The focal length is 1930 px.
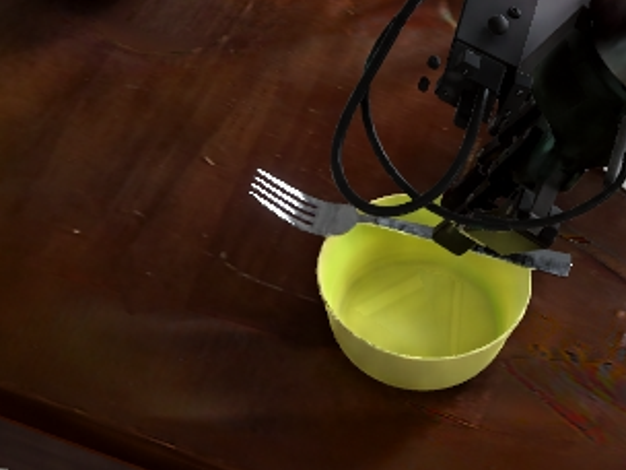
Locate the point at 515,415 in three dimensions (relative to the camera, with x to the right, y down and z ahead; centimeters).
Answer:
(11.3, 10.0, 107.9)

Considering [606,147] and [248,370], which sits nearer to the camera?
[606,147]

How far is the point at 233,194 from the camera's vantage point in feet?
3.851

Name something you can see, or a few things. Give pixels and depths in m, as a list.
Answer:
- silver fork (328, 213): 1.103 m

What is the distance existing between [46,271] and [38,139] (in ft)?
0.348

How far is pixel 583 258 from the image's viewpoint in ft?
3.786

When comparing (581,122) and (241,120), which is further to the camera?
(241,120)

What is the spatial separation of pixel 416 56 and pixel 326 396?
278mm

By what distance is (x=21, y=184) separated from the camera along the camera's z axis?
117.2cm

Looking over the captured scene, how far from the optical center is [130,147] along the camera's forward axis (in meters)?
1.195

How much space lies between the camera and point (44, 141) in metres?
1.195

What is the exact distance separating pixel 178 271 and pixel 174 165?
3.28 inches

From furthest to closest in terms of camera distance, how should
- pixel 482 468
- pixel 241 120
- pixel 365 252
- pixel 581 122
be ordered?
pixel 241 120
pixel 365 252
pixel 482 468
pixel 581 122

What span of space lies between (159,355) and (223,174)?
0.143 metres

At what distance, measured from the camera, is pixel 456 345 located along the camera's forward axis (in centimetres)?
110.3

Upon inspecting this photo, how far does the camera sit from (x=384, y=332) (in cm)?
110.7

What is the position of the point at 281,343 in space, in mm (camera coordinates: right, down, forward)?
(-18, 62, 1103)

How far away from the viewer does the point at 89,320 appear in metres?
1.107
